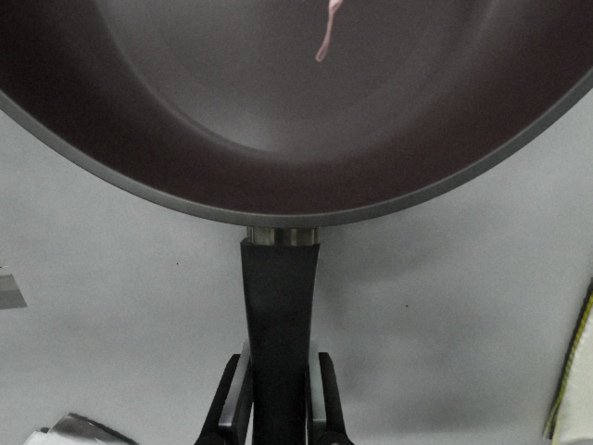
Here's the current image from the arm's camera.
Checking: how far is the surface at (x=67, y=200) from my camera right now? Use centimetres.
approximately 13.9 cm

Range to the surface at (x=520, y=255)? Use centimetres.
approximately 16.0 cm

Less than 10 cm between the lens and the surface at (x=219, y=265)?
nope

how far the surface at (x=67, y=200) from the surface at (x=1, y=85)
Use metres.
approximately 0.100 m

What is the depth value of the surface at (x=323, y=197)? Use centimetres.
approximately 9.9 cm

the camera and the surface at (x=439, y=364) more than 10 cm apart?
yep

